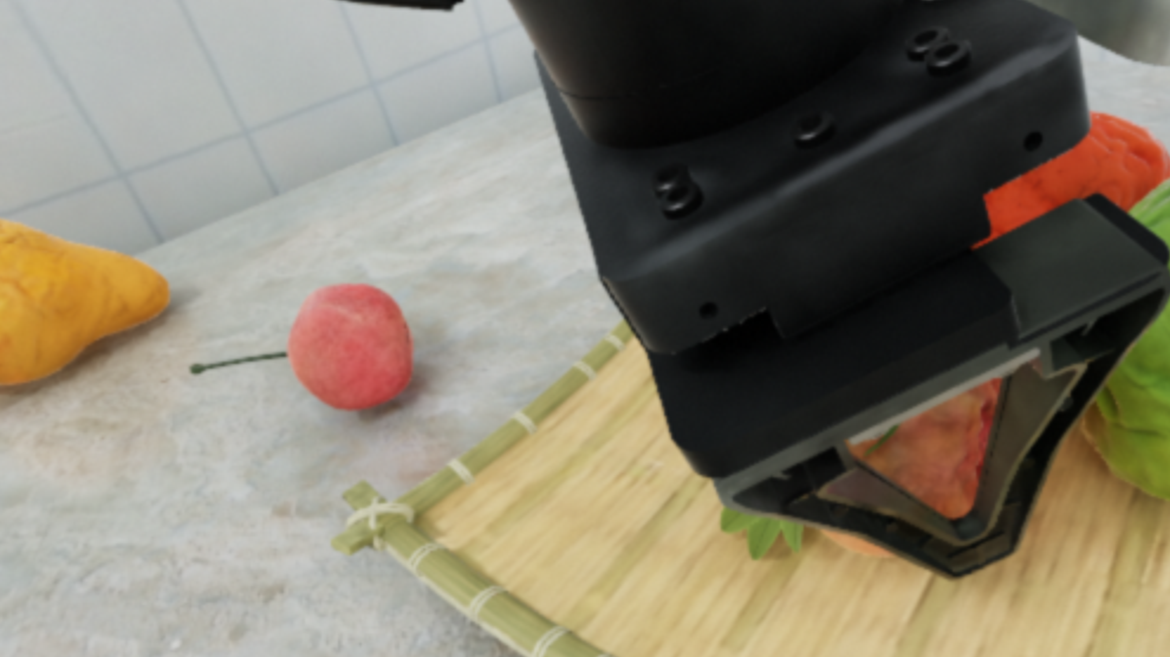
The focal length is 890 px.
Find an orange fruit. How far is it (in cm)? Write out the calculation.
Location: (13, 324)
Endpoints: (55, 236), (55, 370)
Size in the image = 370 - 236 = 134 px
Physical size ~ 5.5 cm
Depth = focal length * physical size / size in the image = 890 * 5.5 / 134 = 36.5 cm
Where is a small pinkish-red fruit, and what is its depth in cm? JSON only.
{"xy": [372, 348], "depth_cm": 28.6}
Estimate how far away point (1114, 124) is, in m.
0.232
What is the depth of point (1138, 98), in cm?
40.6
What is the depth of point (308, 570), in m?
0.245
